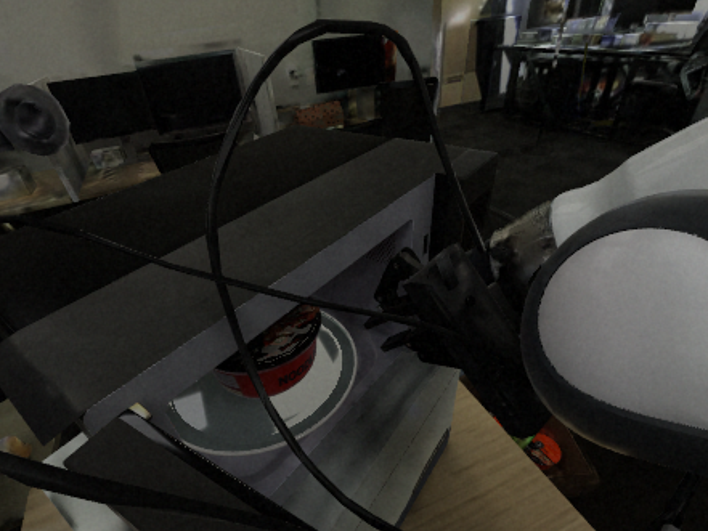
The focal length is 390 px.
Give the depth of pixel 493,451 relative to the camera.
717 millimeters
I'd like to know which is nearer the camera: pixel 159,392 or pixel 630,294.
pixel 630,294
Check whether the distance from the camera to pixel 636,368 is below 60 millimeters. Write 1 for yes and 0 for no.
0
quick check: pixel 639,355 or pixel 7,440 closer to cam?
pixel 639,355
